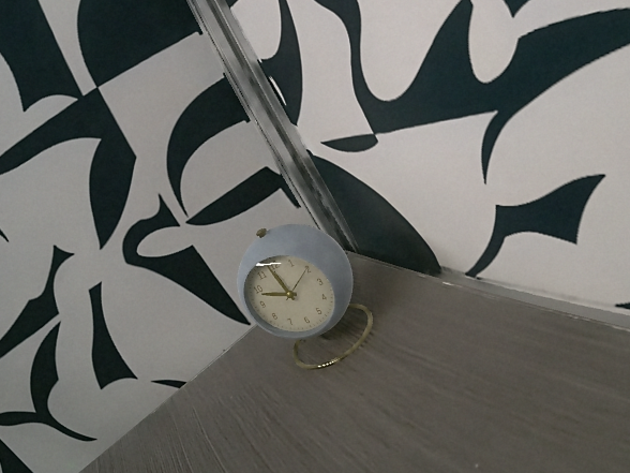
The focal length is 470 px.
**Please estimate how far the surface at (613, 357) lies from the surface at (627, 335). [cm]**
1.7 cm.

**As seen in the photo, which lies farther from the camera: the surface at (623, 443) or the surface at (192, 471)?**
The surface at (192, 471).

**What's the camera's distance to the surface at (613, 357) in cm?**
21.0 cm.

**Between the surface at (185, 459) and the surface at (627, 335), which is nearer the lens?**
The surface at (627, 335).

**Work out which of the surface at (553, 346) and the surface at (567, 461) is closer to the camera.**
The surface at (567, 461).

